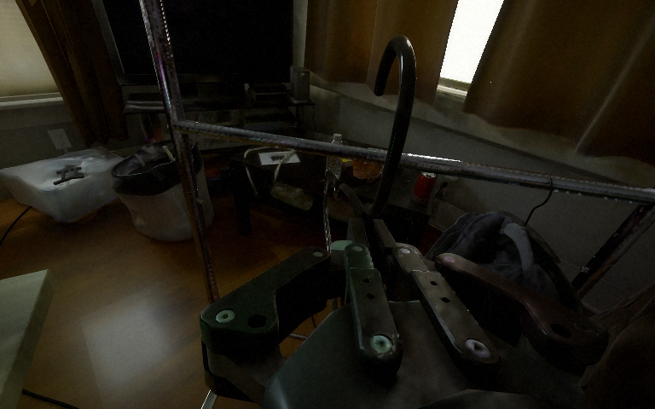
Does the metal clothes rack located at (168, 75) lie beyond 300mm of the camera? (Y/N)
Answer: Y
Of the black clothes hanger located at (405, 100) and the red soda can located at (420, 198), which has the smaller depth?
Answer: the black clothes hanger
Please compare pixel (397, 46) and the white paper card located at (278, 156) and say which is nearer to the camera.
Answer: pixel (397, 46)
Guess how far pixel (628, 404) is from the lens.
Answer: 554mm
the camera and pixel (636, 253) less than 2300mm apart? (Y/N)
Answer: Y
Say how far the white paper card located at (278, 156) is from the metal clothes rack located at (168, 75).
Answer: 922mm
